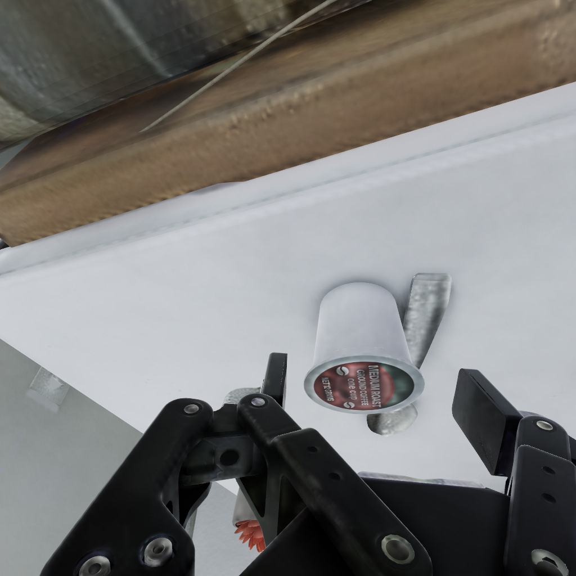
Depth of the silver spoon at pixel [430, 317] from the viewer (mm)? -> about 184 millimeters
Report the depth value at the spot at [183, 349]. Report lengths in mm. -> about 232 millimeters
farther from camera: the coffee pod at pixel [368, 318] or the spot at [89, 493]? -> the spot at [89, 493]
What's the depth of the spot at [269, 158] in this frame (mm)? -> about 176 millimeters
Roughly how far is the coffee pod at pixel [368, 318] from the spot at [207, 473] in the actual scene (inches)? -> about 3 inches
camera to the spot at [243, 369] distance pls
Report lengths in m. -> about 0.24 meters
